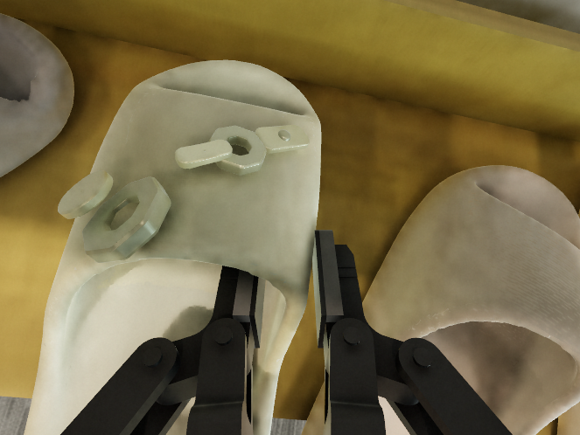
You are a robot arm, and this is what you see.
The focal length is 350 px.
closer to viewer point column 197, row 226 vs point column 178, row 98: point column 197, row 226
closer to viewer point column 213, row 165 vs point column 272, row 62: point column 213, row 165
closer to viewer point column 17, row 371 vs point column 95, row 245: point column 95, row 245
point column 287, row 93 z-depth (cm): 17.3
